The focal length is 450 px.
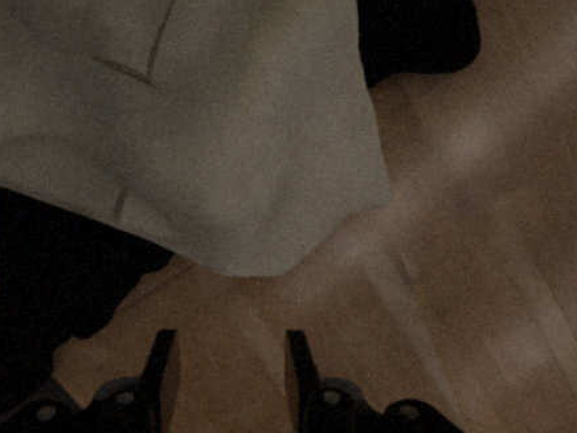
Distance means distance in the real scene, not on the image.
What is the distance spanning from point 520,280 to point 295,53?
315 mm

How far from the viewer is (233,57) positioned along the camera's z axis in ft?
0.809

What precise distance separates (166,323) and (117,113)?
0.792ft

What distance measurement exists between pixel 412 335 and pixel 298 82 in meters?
0.282

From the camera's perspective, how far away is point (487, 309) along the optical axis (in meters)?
0.449

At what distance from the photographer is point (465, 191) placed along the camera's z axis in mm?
413

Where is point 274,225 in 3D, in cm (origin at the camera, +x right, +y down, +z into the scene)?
(-1.0, 0.6, 29.9)

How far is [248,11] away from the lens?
0.817ft

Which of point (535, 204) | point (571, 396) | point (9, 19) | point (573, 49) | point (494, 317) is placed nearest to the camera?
point (9, 19)

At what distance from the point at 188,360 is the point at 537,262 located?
0.342m

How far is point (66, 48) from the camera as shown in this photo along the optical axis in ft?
0.750

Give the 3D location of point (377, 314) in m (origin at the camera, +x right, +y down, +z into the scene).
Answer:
(0.084, 0.093, 0.436)

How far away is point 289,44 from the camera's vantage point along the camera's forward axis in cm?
27.2

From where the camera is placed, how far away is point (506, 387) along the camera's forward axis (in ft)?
1.568

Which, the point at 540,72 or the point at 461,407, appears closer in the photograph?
the point at 540,72

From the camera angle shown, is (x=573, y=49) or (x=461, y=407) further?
(x=461, y=407)

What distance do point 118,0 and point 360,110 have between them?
16.1 centimetres

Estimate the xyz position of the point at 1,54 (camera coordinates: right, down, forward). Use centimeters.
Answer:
(-16.9, -9.6, 24.8)

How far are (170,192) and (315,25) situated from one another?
136mm

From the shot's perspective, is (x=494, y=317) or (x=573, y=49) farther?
(x=494, y=317)

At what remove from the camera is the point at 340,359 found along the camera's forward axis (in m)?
0.445

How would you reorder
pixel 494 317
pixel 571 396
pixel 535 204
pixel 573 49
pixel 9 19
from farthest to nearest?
1. pixel 571 396
2. pixel 494 317
3. pixel 535 204
4. pixel 573 49
5. pixel 9 19

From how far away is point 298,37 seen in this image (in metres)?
0.276
